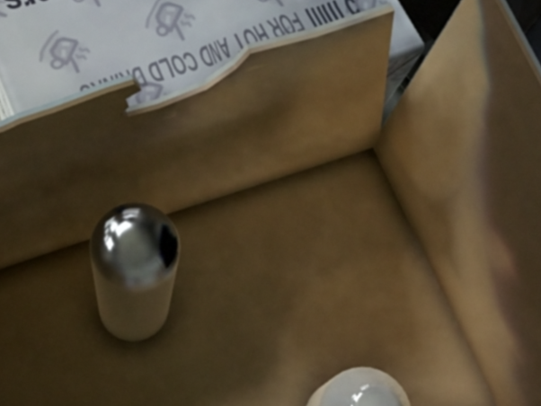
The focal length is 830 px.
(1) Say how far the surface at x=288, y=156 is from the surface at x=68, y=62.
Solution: 93 mm
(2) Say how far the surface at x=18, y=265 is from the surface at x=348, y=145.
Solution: 138 mm
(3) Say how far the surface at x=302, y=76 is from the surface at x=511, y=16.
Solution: 64 mm
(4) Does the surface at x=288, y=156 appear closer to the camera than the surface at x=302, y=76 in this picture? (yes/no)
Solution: No
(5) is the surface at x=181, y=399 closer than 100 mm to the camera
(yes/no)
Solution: No
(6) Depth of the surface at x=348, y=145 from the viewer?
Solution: 340 mm
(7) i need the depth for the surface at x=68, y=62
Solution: 277 mm
